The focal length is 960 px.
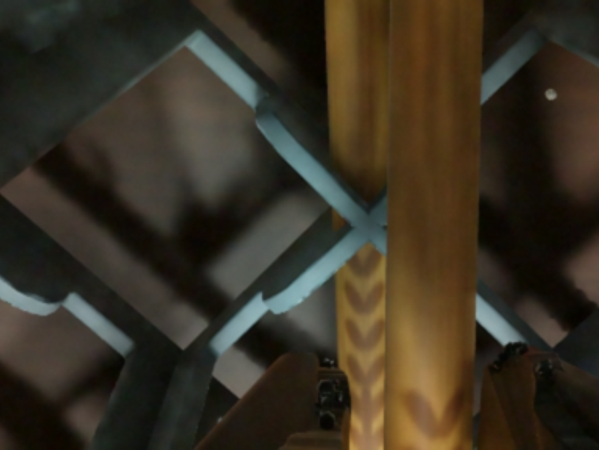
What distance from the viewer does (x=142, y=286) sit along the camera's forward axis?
14.8 centimetres

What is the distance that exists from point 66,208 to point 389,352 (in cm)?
7.4

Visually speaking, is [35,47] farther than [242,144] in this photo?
No

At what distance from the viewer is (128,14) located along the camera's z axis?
3.75 inches

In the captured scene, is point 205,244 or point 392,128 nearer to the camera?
point 392,128

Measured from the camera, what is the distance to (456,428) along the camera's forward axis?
83 mm

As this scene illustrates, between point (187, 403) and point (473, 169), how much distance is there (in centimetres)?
5.2

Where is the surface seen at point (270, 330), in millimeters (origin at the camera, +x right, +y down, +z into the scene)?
(-4, 16, 149)

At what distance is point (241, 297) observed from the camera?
0.438 feet

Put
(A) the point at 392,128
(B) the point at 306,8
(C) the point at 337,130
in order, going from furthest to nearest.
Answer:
(B) the point at 306,8 → (C) the point at 337,130 → (A) the point at 392,128

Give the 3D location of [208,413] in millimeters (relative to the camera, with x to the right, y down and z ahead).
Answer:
(-12, 26, 131)

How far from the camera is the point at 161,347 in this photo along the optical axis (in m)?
0.135

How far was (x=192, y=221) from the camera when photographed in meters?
0.144

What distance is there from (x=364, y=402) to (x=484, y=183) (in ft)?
0.126

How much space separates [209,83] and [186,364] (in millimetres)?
40

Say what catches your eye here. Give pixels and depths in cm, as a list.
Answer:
- wooden chopstick [439,341]: 8.2 cm

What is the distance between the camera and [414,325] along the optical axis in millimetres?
82

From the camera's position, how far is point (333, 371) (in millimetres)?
71
